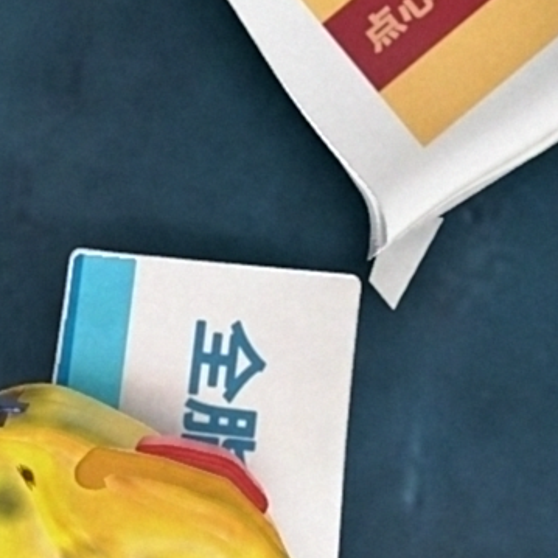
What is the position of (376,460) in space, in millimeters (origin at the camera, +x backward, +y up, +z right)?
(-281, -44, 23)

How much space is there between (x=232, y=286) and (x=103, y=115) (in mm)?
65

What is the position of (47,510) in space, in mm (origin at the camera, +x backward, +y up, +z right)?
(-196, -40, -40)

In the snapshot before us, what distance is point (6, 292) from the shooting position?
0.273m

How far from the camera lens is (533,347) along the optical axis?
0.284 m

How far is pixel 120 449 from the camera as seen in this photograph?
20.4 centimetres

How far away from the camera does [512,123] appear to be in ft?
0.846

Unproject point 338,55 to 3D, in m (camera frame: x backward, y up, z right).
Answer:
(-0.255, 0.050, 0.013)

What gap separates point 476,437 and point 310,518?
2.44 inches

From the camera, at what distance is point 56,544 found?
7.69 inches

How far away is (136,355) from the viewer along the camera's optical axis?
0.233m

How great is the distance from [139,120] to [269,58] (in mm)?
39

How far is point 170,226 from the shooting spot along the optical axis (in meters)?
0.276

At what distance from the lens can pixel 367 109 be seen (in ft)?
0.842

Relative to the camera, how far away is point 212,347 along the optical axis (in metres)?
0.235
